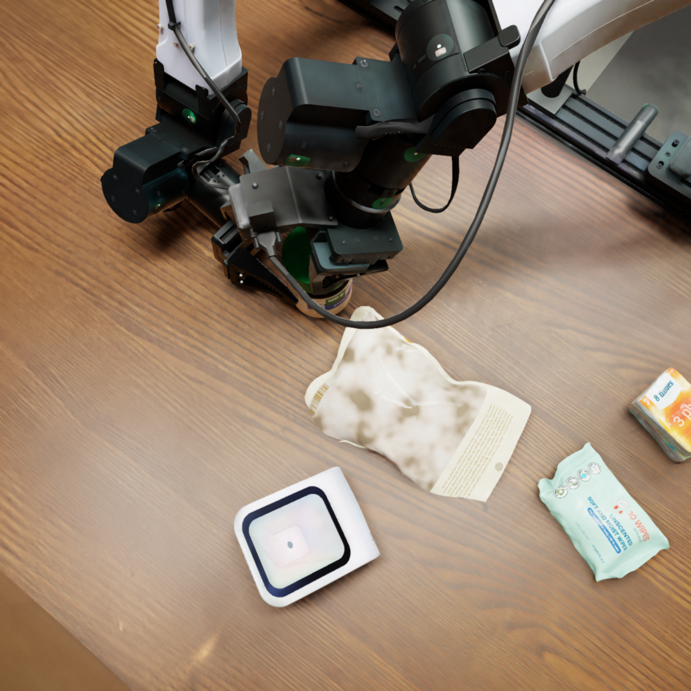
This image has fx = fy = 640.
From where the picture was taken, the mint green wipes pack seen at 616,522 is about 60.9 centimeters away.
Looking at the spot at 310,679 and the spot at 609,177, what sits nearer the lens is the spot at 310,679.
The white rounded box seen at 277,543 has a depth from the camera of 58.1 centimeters.
